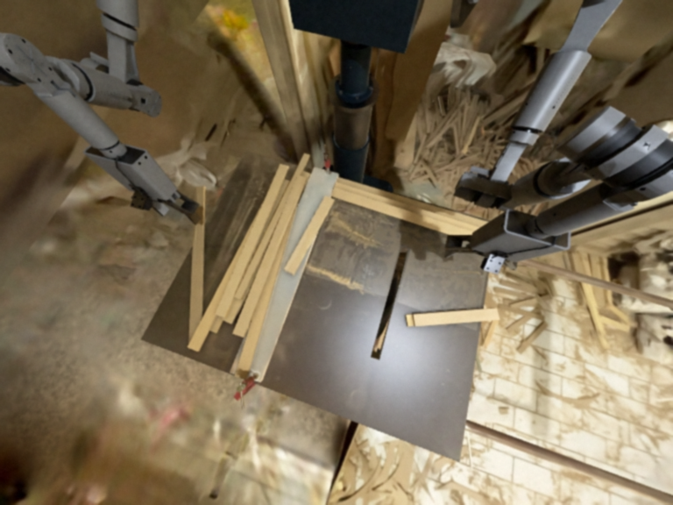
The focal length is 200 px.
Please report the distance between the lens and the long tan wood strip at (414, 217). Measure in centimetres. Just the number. 67.8
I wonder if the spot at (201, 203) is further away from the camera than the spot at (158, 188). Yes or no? Yes
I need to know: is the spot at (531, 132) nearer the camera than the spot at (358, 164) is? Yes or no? Yes
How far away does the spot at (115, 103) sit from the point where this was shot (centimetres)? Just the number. 38.8
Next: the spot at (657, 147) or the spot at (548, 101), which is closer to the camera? spot at (657, 147)
